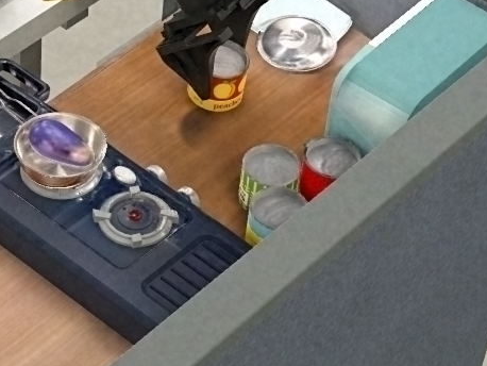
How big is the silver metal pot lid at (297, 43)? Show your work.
Physical size ~ 9.6 cm
Opposite edges: (256, 43), (336, 43)
Size in pixels = 336 - 256 = 80 px
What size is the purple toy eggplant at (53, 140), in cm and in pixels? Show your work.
Physical size ~ 7.3 cm
Opposite edges: (30, 129), (93, 160)
Size in pixels = sqrt((93 - 30)**2 + (160 - 129)**2) = 70 px
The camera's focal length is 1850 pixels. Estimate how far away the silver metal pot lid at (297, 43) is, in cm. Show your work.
Distance from the camera = focal length * physical size / size in pixels = 1850 * 9.6 / 80 = 222.0 cm
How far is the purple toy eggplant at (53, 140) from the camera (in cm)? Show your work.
Distance from the camera = focal length * physical size / size in pixels = 1850 * 7.3 / 70 = 192.9 cm
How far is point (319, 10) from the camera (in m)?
2.232
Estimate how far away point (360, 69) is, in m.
1.956
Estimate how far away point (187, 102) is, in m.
2.116
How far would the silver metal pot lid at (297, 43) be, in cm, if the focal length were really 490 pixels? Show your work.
Distance from the camera = focal length * physical size / size in pixels = 490 * 9.6 / 80 = 58.8 cm
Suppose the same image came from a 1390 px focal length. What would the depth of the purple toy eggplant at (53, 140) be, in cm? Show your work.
Distance from the camera = focal length * physical size / size in pixels = 1390 * 7.3 / 70 = 145.0 cm
